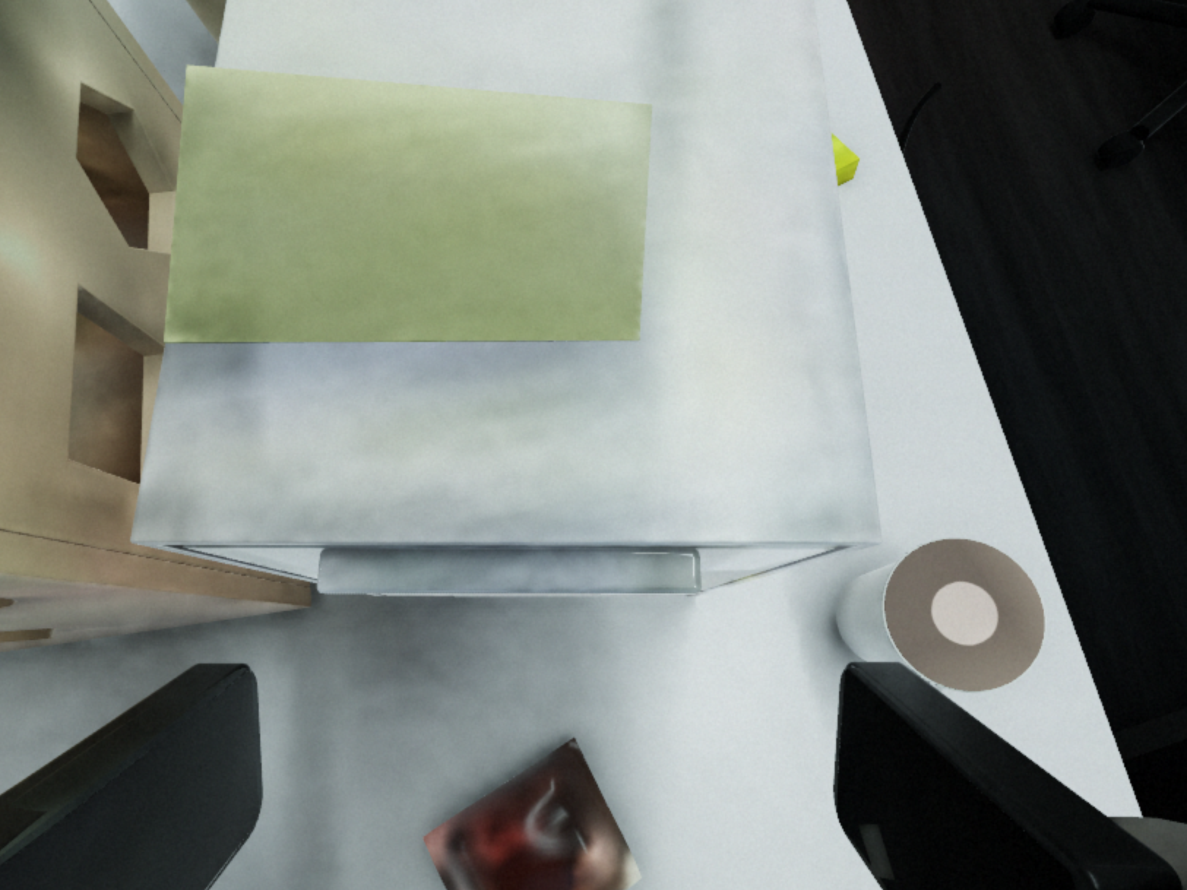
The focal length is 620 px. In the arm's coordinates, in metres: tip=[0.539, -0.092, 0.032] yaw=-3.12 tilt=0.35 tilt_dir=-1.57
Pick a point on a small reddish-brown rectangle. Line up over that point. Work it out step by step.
Small reddish-brown rectangle: at (550, 857)
Where the gripper would land: (558, 664)
Error right in the image ≈ -0.002 m
Error up in the image ≈ -0.054 m
Image right, in the arm's axes = (cos(yaw), sin(yaw)) = (cos(-3.12), sin(-3.12)) = (-1.000, -0.022)
Image up, in the arm's axes = (-sin(yaw), cos(yaw)) = (0.022, -1.000)
Move = error right × image right + error up × image up = -0.002 × (-1.000, -0.022) + (-0.054) × (0.022, -1.000) = (0.001, 0.054) m
Target = tip + move = (0.539, -0.092) + (0.001, 0.054) = (0.540, -0.038) m
Distance to move = √(0.001² + 0.054²) = 0.054 m
Lined up before the move (within 0.02 m)? 0.054 ≥ 0.02, so no
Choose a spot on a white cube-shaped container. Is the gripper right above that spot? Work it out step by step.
White cube-shaped container: at (377, 357)
Where the gripper would land: (558, 664)
Error right in the image ≈ -0.029 m
Error up in the image ≈ 0.054 m
Image right, in the arm's axes = (cos(yaw), sin(yaw)) = (cos(-3.12), sin(-3.12)) = (-1.000, -0.022)
Image up, in the arm's axes = (-sin(yaw), cos(yaw)) = (0.022, -1.000)
Move = error right × image right + error up × image up = -0.029 × (-1.000, -0.022) + 0.054 × (0.022, -1.000) = (0.030, -0.053) m
Target = tip + move = (0.539, -0.092) + (0.030, -0.053) = (0.569, -0.145) m
Distance to move = √(0.030² + (-0.053)²) = 0.061 m
Lined up (within 0.02 m)? 0.061 ≥ 0.02, so no
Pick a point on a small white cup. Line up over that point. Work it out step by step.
Small white cup: at (972, 614)
Where the gripper would land: (558, 664)
Error right in the image ≈ 0.117 m
Error up in the image ≈ 0.015 m
Image right, in the arm's axes = (cos(yaw), sin(yaw)) = (cos(-3.12), sin(-3.12)) = (-1.000, -0.022)
Image up, in the arm's axes = (-sin(yaw), cos(yaw)) = (0.022, -1.000)
Move = error right × image right + error up × image up = 0.117 × (-1.000, -0.022) + 0.015 × (0.022, -1.000) = (-0.117, -0.018) m
Target = tip + move = (0.539, -0.092) + (-0.117, -0.018) = (0.422, -0.110) m
Distance to move = √((-0.117)² + (-0.018)²) = 0.118 m
Lined up before the move (within 0.02 m)? 0.118 ≥ 0.02, so no
